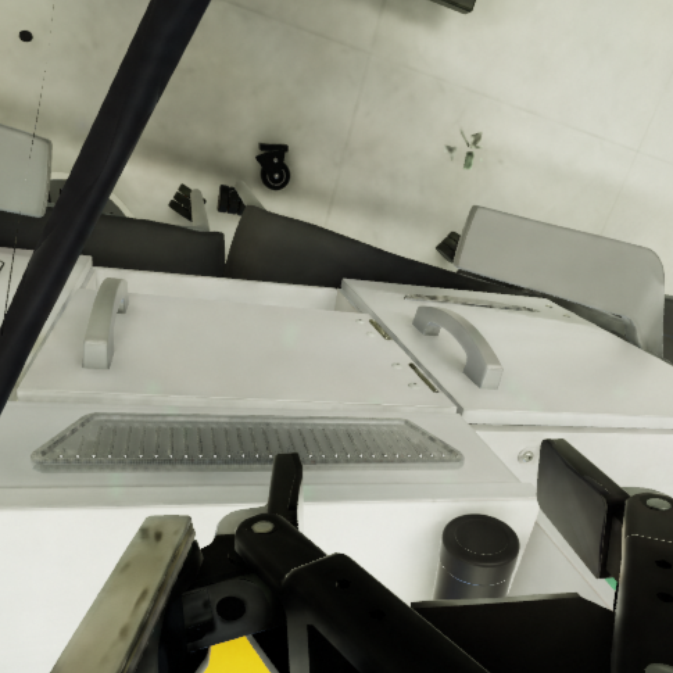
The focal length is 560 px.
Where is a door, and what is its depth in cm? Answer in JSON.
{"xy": [179, 337], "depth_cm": 36.8}
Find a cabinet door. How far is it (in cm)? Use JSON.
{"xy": [558, 354], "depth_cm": 46.9}
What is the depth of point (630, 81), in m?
1.088
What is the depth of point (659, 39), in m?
1.067
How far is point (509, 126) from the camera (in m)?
1.069
